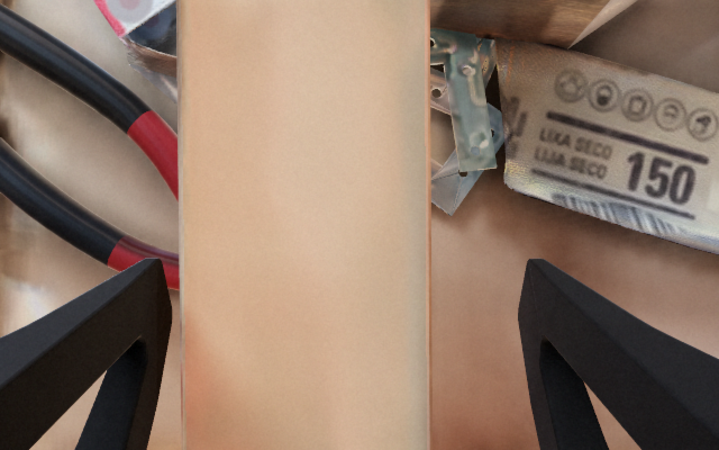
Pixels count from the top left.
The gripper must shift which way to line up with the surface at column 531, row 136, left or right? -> right
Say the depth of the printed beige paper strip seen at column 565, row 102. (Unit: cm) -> 22.6
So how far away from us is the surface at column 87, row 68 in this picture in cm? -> 21.3
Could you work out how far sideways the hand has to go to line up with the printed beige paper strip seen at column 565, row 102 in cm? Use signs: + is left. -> -7.5
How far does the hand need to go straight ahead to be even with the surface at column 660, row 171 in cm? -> 10.4
